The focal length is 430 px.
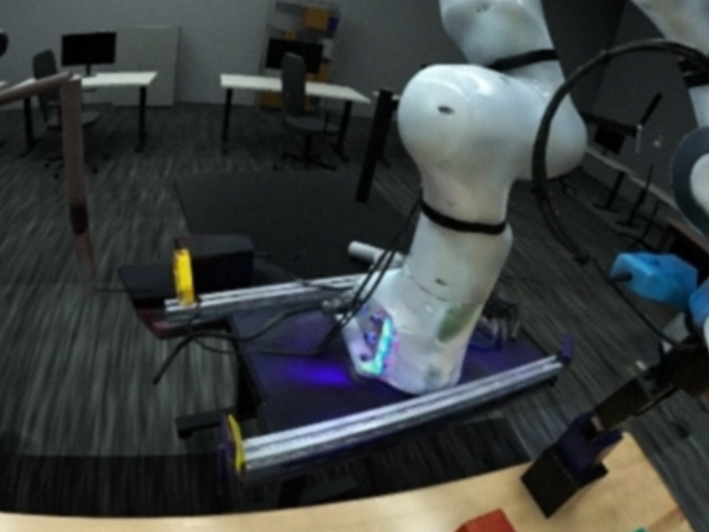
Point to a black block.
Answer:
[561,488]

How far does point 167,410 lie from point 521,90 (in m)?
1.65

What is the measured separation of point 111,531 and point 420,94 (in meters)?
0.48

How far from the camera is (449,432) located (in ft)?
5.79

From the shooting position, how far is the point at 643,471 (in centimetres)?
50.2

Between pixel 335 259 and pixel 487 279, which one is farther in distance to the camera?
pixel 335 259

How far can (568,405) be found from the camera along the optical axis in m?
2.07

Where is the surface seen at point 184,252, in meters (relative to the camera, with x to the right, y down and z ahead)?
(-0.232, -0.022, 0.561)

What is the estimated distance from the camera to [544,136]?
277 millimetres

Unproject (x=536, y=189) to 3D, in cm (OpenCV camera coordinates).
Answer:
(13.1, -5.7, 29.2)

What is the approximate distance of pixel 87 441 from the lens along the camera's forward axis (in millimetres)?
1311

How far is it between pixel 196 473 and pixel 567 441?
133.5cm

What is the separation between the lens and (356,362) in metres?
0.55

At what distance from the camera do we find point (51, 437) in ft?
4.16

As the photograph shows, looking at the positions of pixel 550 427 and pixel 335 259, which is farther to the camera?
pixel 550 427

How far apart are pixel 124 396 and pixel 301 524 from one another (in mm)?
1493

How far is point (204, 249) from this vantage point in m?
0.61

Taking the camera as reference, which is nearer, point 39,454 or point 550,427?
point 39,454
